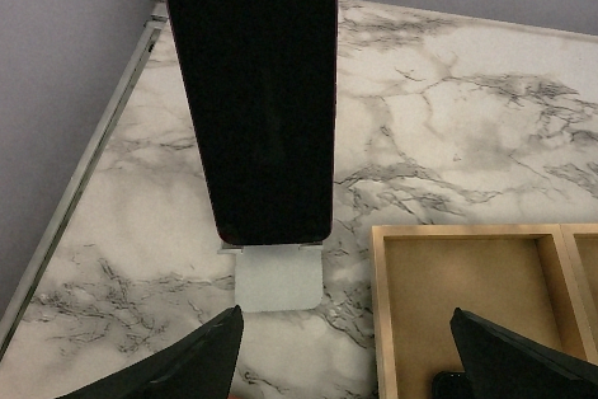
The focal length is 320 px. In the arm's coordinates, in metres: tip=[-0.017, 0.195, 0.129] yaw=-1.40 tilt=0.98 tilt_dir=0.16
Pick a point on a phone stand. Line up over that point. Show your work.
Phone stand: at (268, 281)
Where the gripper would land: (328, 305)
Gap right in the image ~ -0.046 m
Gap up in the image ~ 0.018 m
Image right, in the arm's axes = (cos(yaw), sin(yaw)) = (cos(-1.40), sin(-1.40)) = (0.170, -0.985)
Image up, in the arm's axes = (-sin(yaw), cos(yaw)) = (0.985, 0.170)
Move = gap right * image right + gap up * image up = -0.046 * (0.170, -0.985) + 0.018 * (0.985, 0.170) = (0.010, 0.048) m
New position = tip + move = (-0.017, 0.195) + (0.010, 0.048) = (-0.007, 0.243) m
Length of the move = sqrt(0.010**2 + 0.048**2) = 0.049 m
Lined up already (within 0.02 m)? 0.049 >= 0.02, so no
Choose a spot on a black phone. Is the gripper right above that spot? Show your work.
Black phone: at (230, 29)
Where the gripper would land: (328, 305)
Gap right in the image ~ -0.048 m
Gap up in the image ~ 0.110 m
Image right, in the arm's axes = (cos(yaw), sin(yaw)) = (cos(-1.40), sin(-1.40)) = (0.170, -0.985)
Image up, in the arm's axes = (-sin(yaw), cos(yaw)) = (0.985, 0.170)
Move = gap right * image right + gap up * image up = -0.048 * (0.170, -0.985) + 0.110 * (0.985, 0.170) = (0.100, 0.066) m
New position = tip + move = (-0.017, 0.195) + (0.100, 0.066) = (0.083, 0.261) m
Length of the move = sqrt(0.100**2 + 0.066**2) = 0.120 m
Lined up (within 0.02 m)? 0.120 >= 0.02, so no
